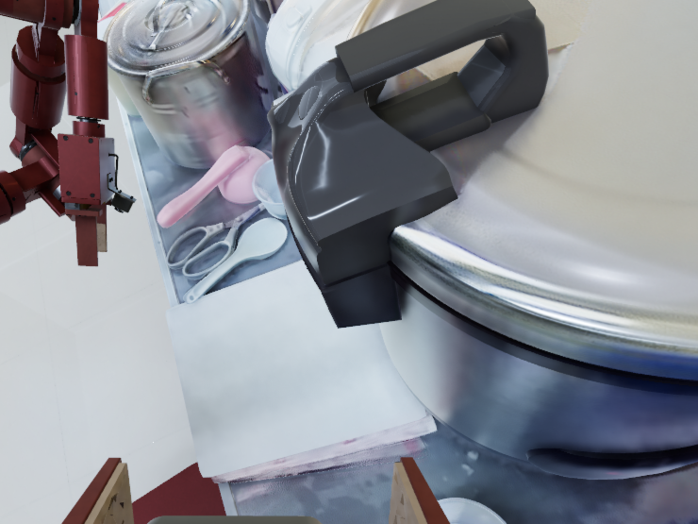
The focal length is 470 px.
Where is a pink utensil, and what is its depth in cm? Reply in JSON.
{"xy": [229, 181], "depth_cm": 71.4}
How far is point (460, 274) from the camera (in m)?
0.230
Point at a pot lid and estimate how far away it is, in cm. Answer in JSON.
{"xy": [172, 34], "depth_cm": 64.0}
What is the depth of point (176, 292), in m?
0.688
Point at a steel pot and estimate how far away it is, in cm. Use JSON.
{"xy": [221, 114], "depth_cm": 69.8}
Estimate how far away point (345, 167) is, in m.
0.240
